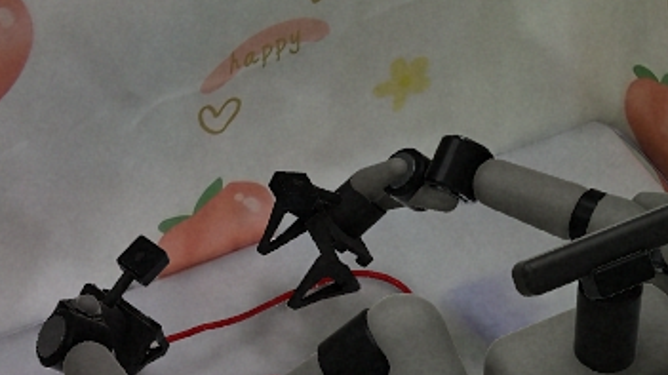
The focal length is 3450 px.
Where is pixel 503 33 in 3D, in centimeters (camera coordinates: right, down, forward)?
(19.6, -17.8, 399.2)

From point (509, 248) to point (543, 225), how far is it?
33.0 centimetres

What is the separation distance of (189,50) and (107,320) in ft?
1.01

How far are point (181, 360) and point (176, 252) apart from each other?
0.14m

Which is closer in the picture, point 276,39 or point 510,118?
point 276,39

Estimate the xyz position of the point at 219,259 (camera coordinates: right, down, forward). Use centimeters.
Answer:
(-13.2, 8.4, 400.0)

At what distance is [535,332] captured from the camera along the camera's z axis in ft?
10.70

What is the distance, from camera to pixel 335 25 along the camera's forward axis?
384.8 cm

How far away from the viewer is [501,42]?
4.00 metres

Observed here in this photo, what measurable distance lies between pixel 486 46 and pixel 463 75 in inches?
1.70

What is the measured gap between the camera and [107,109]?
12.285 feet

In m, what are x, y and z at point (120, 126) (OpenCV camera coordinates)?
(-0.233, -0.067, 3.770)

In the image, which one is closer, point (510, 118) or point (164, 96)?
point (164, 96)

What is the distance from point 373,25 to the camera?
3.88 metres

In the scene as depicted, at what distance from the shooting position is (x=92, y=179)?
12.504 ft

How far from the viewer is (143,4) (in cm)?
366.6

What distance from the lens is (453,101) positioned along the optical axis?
402.4cm

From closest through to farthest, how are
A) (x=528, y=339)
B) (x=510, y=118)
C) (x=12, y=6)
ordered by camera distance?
1. (x=528, y=339)
2. (x=12, y=6)
3. (x=510, y=118)

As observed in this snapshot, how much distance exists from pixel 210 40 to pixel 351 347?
630 mm

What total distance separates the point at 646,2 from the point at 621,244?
90.3cm

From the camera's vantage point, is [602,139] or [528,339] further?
[602,139]

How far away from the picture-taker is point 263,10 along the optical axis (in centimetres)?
377.2

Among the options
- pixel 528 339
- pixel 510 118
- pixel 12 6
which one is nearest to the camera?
pixel 528 339
